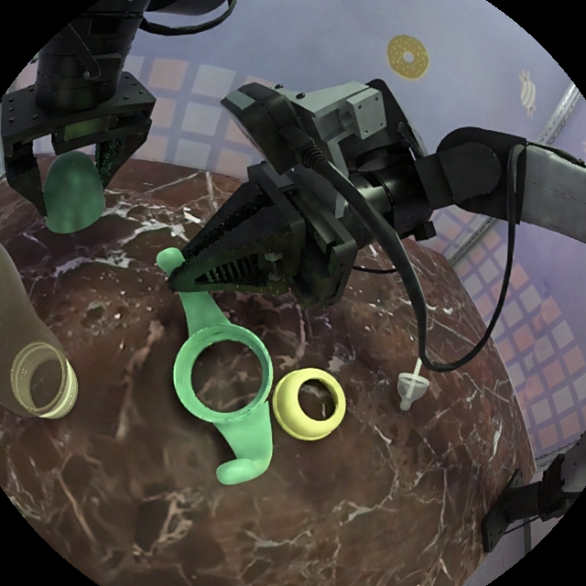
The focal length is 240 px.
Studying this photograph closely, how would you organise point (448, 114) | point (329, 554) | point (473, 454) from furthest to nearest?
point (448, 114), point (473, 454), point (329, 554)

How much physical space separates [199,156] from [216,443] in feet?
1.351

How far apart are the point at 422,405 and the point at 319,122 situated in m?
0.304

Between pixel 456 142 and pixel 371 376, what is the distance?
0.758ft

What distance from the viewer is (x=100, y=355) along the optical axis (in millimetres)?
141

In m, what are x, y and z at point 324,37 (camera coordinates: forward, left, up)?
(0.218, -0.048, 0.389)

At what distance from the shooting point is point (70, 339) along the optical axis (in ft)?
0.435

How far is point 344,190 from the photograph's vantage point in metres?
0.073

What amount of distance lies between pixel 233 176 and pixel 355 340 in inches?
13.43

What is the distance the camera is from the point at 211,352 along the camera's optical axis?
0.618 feet

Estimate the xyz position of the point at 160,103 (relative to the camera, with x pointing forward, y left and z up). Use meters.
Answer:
(0.259, 0.210, 0.302)

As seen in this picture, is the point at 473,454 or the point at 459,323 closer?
the point at 473,454

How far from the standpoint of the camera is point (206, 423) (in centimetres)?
15.1

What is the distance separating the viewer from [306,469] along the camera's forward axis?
15.6 cm

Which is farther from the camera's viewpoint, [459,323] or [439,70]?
[459,323]

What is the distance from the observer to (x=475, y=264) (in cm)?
60.9

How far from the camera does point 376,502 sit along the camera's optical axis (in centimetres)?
15.2

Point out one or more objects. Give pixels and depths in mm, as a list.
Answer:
- green bottle handle [207, 319]: 166 mm
- green round dome cap [73, 204]: 119 mm
- translucent bottle teat [407, 391]: 224 mm
- yellow collar [291, 425]: 166 mm
